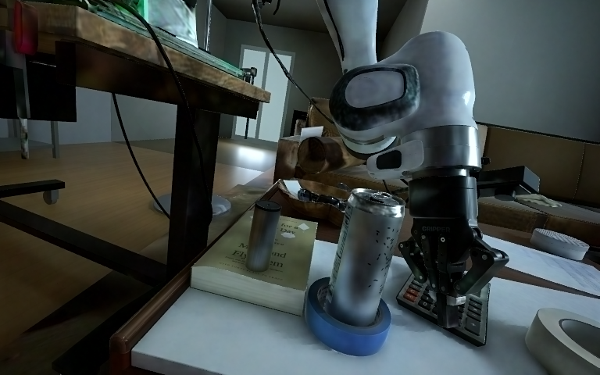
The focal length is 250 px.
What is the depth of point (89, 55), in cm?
35.1
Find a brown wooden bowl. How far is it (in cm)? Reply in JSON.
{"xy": [332, 212], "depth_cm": 55.9}
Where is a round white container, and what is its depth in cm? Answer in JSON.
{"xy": [535, 241], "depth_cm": 69.6}
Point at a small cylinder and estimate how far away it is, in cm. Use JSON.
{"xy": [265, 225], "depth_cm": 28.3}
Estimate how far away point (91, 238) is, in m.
0.879
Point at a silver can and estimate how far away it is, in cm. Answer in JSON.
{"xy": [378, 219], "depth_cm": 23.0}
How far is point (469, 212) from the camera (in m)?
0.278
